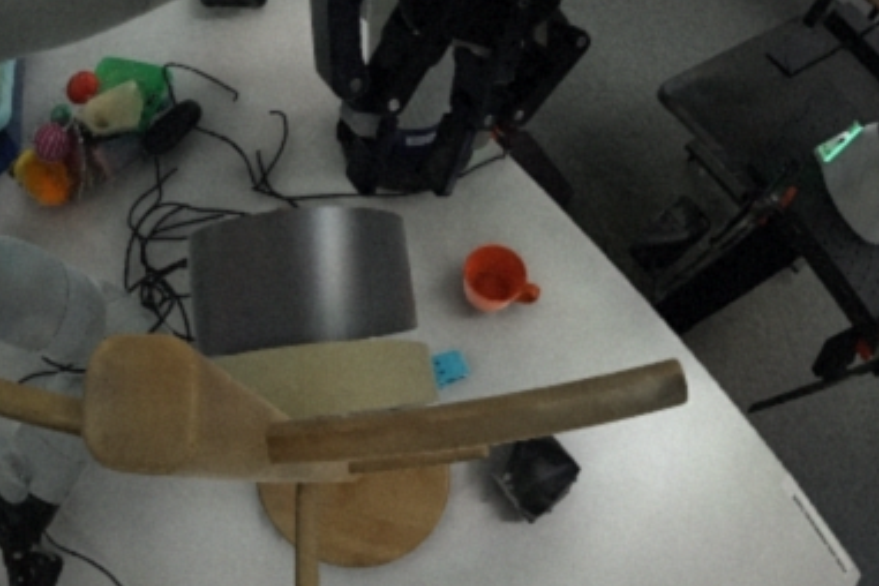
Input: need width of the red cup at 490,275
Output: around 2.5 inches
Input: For this image, determine the depth of the silver duct tape roll at 317,298.
Output: around 6.1 inches
Input: how far the black faceted block at 541,464 from the red cup at 490,275
Output: around 7.5 inches
